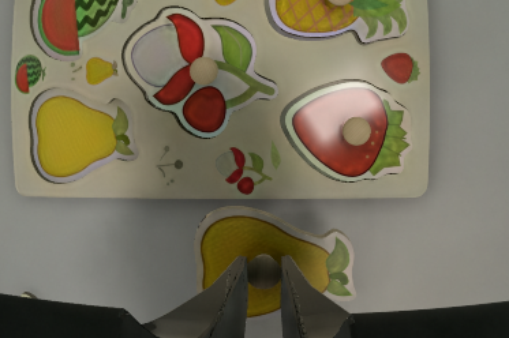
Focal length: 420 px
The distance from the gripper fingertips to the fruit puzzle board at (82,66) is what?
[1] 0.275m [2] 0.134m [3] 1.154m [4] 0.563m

[2]

